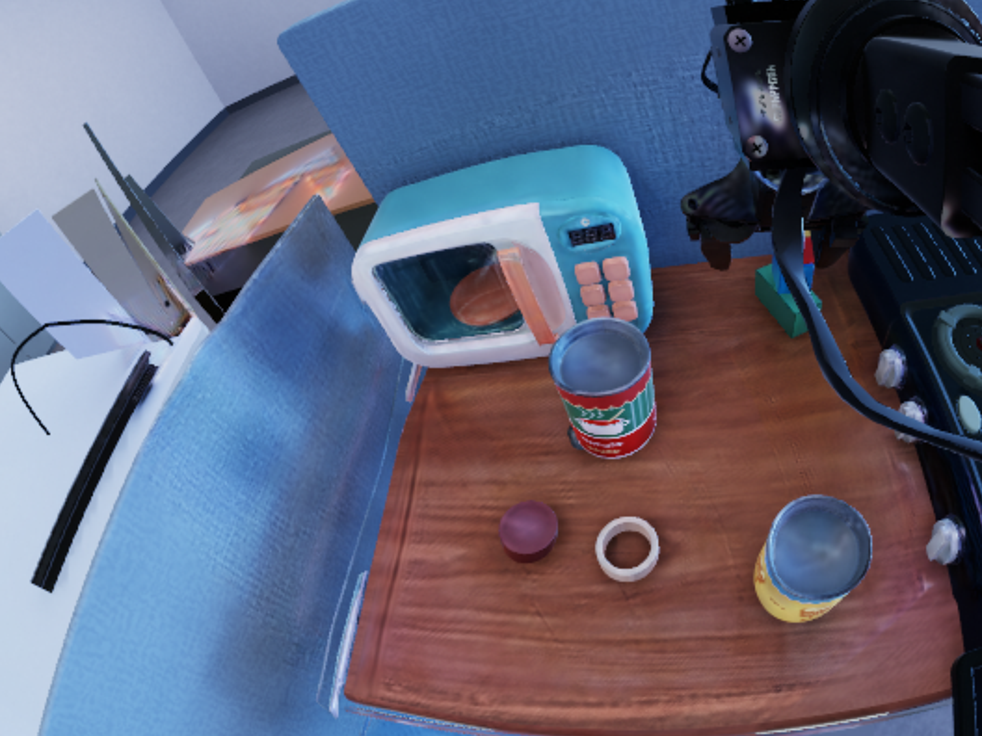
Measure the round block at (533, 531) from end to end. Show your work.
Actual size ≈ 4.0 cm
Edges: (498, 531), (557, 531)
Size in pixels = 557 - 498 = 59 px
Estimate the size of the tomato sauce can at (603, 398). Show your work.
Actual size ≈ 10.3 cm
Edges: (595, 317), (609, 459)
Size in pixels = sqrt((609 - 595)^2 + (459 - 317)^2) = 143 px
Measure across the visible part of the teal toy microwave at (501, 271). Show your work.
Actual size ≈ 16.7 cm
Edges: (474, 165), (523, 358)
Size in pixels = sqrt((523 - 474)^2 + (358 - 165)^2) = 199 px
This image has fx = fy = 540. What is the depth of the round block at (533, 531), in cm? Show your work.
Distance = focal length * actual size / size in pixels = 540 * 4.0 / 59 = 36.6 cm
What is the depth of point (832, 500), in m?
0.251
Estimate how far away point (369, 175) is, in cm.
46.4
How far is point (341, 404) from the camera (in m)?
0.611
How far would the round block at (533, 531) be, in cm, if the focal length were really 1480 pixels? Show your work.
Distance = focal length * actual size / size in pixels = 1480 * 4.0 / 59 = 100.3 cm
